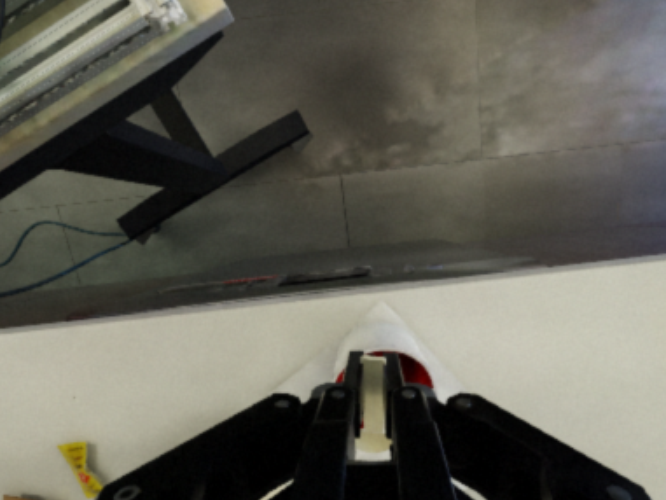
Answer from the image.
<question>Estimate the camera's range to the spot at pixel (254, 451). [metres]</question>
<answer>0.12 m, roughly.</answer>
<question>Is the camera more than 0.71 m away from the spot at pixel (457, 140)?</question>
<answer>yes</answer>
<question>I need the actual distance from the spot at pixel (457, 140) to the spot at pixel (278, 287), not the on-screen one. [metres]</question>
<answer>About 0.95 m apart.</answer>
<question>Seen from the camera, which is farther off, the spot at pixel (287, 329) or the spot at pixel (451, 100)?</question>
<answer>The spot at pixel (451, 100) is more distant.</answer>
